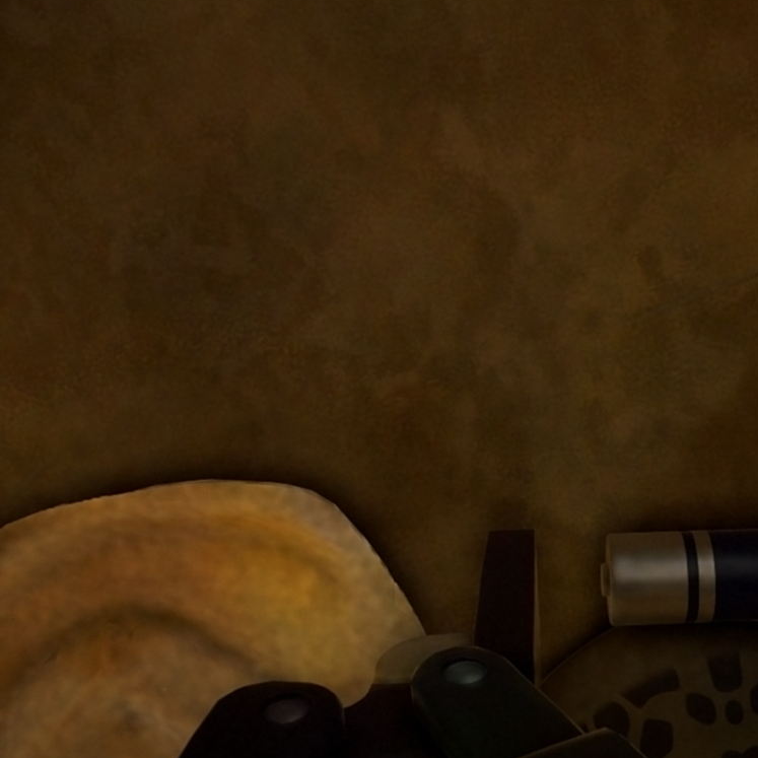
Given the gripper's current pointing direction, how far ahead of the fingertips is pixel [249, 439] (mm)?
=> That'd be 7 mm.
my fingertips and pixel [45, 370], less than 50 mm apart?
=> no
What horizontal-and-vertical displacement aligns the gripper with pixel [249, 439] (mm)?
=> 77 mm left and 17 mm up, then it's aligned.
